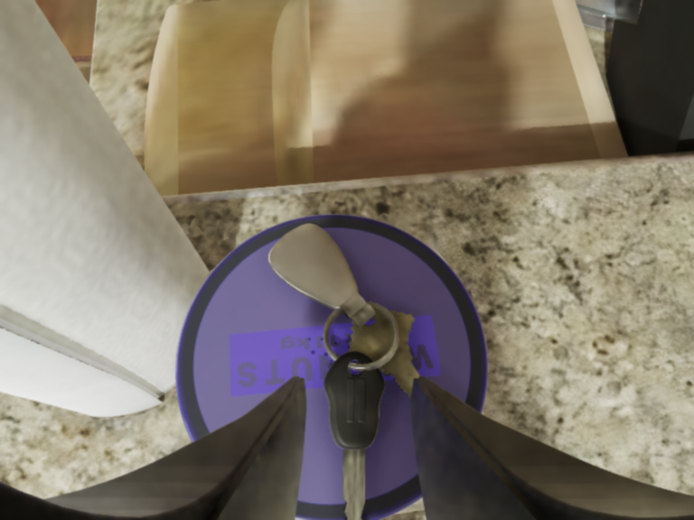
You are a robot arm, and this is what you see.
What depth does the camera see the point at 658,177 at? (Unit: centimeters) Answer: 41.6 cm
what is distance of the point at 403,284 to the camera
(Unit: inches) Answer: 7.9 in
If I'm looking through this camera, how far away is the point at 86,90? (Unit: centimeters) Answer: 18.9 cm
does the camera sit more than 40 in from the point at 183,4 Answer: no
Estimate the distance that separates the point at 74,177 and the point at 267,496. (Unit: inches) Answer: 5.7 in
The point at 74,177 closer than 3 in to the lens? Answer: no
